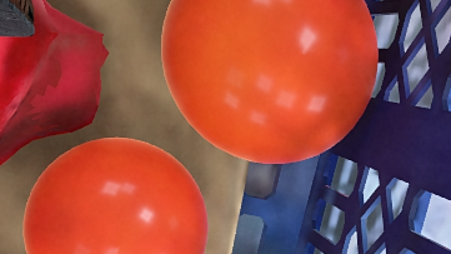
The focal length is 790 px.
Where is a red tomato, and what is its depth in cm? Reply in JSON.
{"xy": [125, 200], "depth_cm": 23.8}
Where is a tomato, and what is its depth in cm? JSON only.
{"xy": [292, 50], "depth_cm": 23.1}
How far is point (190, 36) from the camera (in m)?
0.23
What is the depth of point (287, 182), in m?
0.31
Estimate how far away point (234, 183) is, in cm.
30.3
